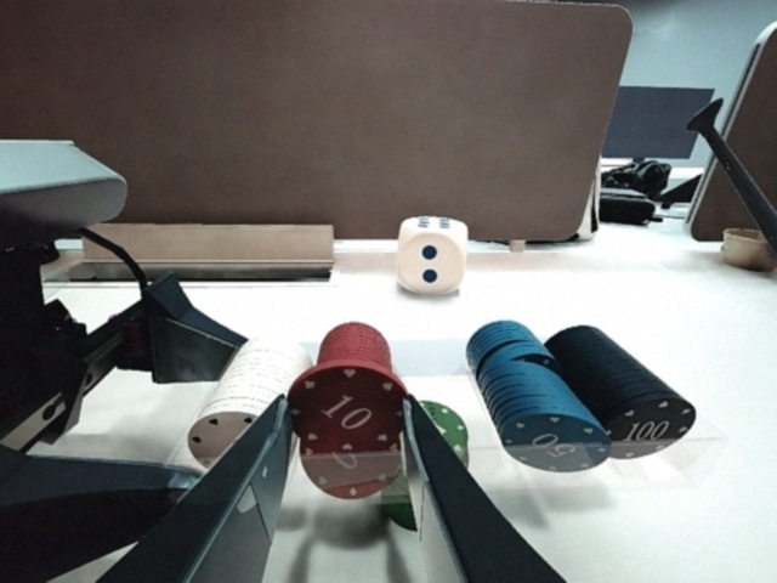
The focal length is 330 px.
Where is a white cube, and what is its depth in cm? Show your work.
Pixel: (424, 272)
Edges: (431, 217), (431, 293)
Apparent span = 293 - 217 = 76 px
Real span ≈ 10.1 cm
Distance = focal length × real span / apparent span = 330 × 10.1 / 76 = 43.9 cm
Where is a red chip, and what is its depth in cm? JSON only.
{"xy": [362, 398], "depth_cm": 10.0}
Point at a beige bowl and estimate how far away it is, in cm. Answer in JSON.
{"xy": [743, 247], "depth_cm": 51.2}
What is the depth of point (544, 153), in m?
0.516
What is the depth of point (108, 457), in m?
0.200
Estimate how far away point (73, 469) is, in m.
0.102
